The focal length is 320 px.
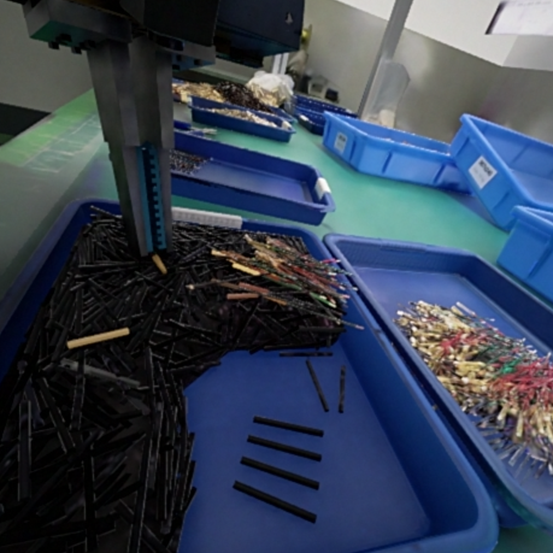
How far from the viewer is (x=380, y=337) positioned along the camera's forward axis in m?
0.16

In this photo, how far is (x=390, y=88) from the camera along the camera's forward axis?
1.12 metres

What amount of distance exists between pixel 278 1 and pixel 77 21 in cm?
9.0

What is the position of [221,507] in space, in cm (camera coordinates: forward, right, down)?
(9.9, -1.8, 7.7)

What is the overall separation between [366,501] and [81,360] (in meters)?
0.11

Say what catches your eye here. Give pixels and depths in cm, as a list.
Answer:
- black sleeve (300,453): 11.8 cm
- blue tray (230,187): 30.7 cm

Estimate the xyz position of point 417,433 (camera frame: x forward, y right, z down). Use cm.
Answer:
(12.4, 5.7, 6.4)

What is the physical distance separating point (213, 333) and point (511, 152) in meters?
0.79

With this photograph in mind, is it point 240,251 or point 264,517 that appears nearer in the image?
point 264,517

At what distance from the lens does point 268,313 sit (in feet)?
0.54

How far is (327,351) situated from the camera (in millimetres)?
176

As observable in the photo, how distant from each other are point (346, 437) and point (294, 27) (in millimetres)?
195

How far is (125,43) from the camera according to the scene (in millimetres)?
131

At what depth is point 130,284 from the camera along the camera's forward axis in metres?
0.15

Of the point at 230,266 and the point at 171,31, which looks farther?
the point at 230,266

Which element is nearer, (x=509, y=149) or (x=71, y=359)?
(x=71, y=359)

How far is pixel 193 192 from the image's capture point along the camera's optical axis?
1.039ft

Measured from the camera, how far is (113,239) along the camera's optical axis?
0.593 ft
